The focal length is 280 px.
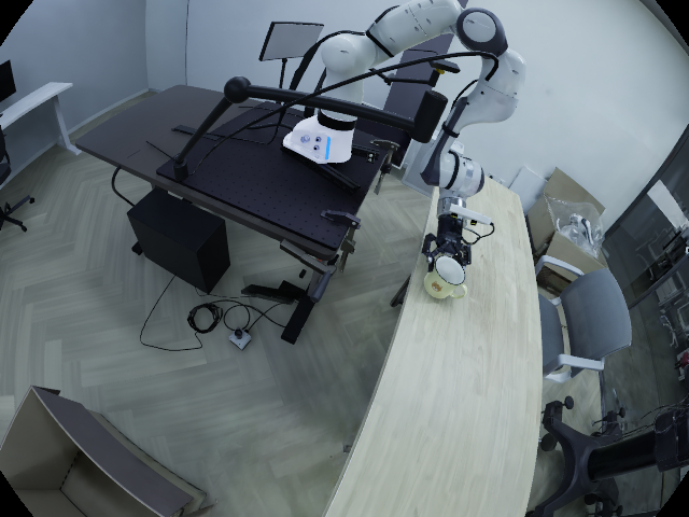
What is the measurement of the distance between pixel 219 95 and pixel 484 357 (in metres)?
1.50

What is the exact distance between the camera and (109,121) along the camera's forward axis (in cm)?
80.9

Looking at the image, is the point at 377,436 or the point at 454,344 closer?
the point at 377,436

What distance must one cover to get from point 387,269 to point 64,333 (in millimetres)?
1951

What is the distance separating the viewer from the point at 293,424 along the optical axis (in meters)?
1.03

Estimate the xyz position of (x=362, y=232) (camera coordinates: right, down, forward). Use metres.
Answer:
(0.118, -0.176, 1.846)

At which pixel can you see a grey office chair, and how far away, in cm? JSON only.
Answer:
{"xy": [609, 334], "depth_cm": 78.8}

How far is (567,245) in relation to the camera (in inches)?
64.81

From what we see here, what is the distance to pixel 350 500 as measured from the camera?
391 millimetres

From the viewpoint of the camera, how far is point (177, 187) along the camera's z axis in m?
0.66

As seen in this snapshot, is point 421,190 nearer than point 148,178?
No

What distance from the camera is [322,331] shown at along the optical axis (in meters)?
1.35

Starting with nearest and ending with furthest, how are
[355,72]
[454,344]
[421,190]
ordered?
[355,72] → [454,344] → [421,190]

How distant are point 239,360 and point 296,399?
31.3cm

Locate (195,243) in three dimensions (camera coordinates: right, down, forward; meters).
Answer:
(-0.627, -0.061, 1.056)

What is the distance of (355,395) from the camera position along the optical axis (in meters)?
1.18

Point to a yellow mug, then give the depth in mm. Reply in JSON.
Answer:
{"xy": [435, 281], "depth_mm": 706}

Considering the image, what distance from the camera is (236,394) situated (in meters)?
1.05

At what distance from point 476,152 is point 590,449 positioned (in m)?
2.42
